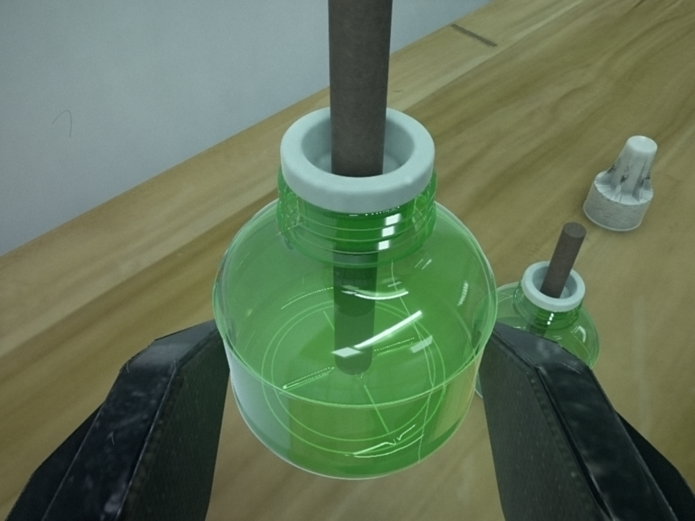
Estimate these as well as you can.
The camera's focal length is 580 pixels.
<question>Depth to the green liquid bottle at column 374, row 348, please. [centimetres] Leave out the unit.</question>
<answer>7.7</answer>
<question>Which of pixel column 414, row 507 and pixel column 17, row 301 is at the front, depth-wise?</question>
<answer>pixel column 414, row 507</answer>
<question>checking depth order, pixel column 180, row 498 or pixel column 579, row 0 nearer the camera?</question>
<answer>pixel column 180, row 498</answer>
